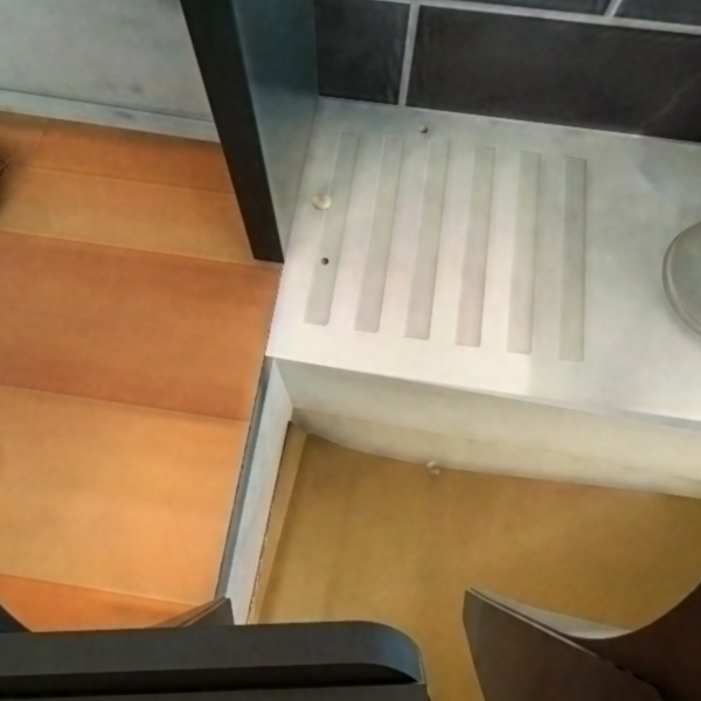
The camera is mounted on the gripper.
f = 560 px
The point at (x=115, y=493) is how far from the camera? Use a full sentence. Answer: The camera is separated from the point at (x=115, y=493) by 190 mm.
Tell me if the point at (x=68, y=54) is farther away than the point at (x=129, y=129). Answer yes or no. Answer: no
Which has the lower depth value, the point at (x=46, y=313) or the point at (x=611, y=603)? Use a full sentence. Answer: Comparing the point at (x=46, y=313) with the point at (x=611, y=603), the nearer to the camera is the point at (x=46, y=313).
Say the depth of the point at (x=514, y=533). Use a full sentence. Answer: From the lens, the point at (x=514, y=533) is about 265 mm away.
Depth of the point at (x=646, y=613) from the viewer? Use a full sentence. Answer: The point at (x=646, y=613) sits 255 mm from the camera.
